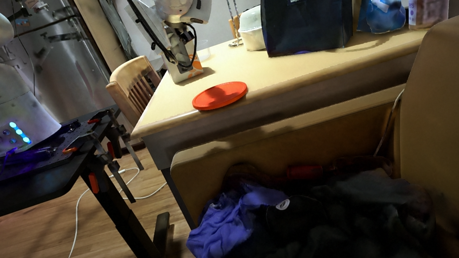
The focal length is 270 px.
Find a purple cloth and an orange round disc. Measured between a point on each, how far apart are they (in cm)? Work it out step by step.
Purple cloth: pixel (218, 224), depth ≈ 60.7 cm
Orange round disc: pixel (210, 101), depth ≈ 70.5 cm
Gap across the image ≈ 29.2 cm
Depth gap = 70.5 − 60.7 = 9.8 cm
Distance = √(gap across the image² + depth gap²) = √(29.2² + 9.8²) = 30.8 cm
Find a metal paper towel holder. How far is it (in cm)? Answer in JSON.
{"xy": [235, 41], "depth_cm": 135.3}
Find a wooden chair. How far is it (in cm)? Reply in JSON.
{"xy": [132, 99], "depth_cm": 100.7}
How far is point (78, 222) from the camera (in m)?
1.769
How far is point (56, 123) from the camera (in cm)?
87.5
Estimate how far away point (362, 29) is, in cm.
86.0
